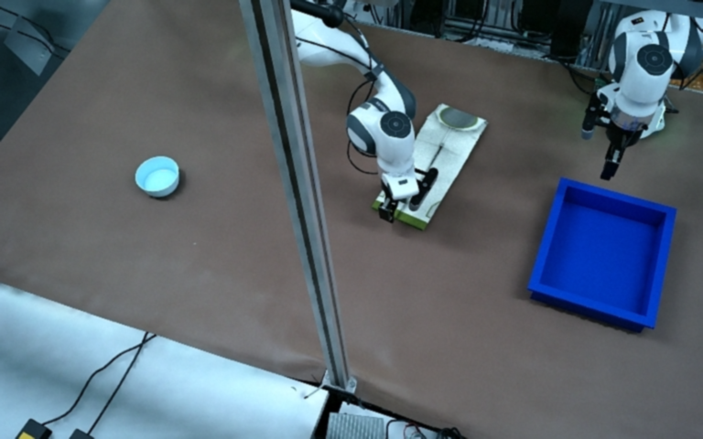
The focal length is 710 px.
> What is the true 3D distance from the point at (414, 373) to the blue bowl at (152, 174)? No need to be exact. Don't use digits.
Ninety-four centimetres.
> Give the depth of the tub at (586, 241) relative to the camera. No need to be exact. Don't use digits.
One hundred eighty-one centimetres.
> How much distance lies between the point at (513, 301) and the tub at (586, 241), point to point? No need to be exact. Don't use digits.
Twenty-six centimetres.
